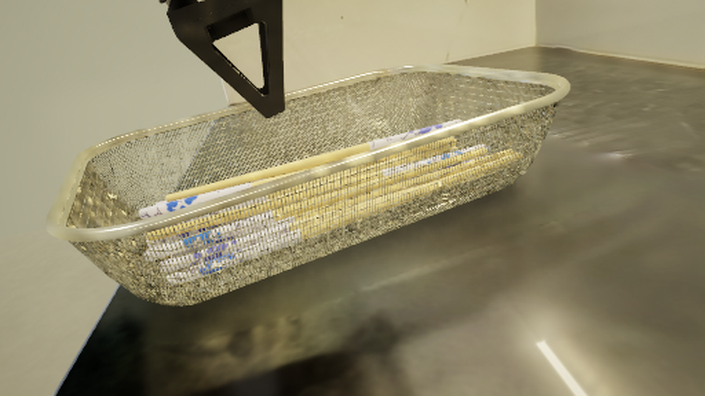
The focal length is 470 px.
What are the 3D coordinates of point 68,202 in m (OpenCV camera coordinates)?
(-0.142, 0.002, 0.234)

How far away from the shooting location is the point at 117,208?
315mm

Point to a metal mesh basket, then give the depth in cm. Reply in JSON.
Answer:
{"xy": [81, 202], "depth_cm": 26.2}

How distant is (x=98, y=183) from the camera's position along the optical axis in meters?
0.317

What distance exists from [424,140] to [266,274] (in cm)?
10.5

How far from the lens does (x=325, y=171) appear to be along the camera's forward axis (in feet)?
0.676

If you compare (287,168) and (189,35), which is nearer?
(189,35)

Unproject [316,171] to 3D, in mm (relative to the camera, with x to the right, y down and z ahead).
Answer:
(-16, -12, 205)

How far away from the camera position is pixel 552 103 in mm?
256

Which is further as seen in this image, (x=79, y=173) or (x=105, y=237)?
(x=79, y=173)

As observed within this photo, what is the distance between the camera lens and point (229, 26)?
286 millimetres

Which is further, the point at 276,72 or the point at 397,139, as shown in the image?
the point at 397,139

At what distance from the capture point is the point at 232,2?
274 millimetres

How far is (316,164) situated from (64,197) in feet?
0.536

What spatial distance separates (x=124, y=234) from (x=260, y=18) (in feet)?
0.534

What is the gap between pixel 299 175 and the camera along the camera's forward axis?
202 millimetres

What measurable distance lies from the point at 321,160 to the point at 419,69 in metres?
0.139

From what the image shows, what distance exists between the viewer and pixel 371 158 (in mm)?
213
